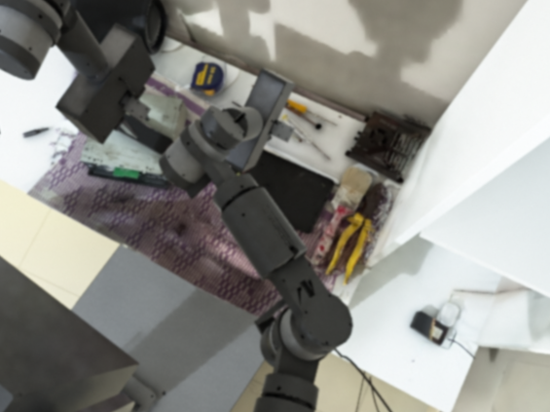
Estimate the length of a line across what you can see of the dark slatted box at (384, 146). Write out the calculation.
Actual size ≈ 10.2 cm
Edge pixels: (373, 169), (397, 121)
Apparent size = √((397 - 373)² + (169 - 121)²) = 54 px
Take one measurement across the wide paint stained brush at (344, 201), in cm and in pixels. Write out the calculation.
Actual size ≈ 20.9 cm
Edge pixels: (314, 263), (362, 168)
Apparent size = √((362 - 314)² + (263 - 168)²) = 106 px
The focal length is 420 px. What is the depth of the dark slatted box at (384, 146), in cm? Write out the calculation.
Distance = focal length × actual size / apparent size = 420 × 10.2 / 54 = 79.3 cm
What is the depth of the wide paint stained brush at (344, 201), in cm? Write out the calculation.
Distance = focal length × actual size / apparent size = 420 × 20.9 / 106 = 82.8 cm
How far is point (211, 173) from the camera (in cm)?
50.9
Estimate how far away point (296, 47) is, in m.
0.773
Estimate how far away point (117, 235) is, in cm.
83.3
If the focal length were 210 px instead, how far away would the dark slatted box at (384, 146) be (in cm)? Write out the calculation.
Distance = focal length × actual size / apparent size = 210 × 10.2 / 54 = 39.7 cm
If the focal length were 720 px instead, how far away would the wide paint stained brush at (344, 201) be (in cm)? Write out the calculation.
Distance = focal length × actual size / apparent size = 720 × 20.9 / 106 = 142.0 cm
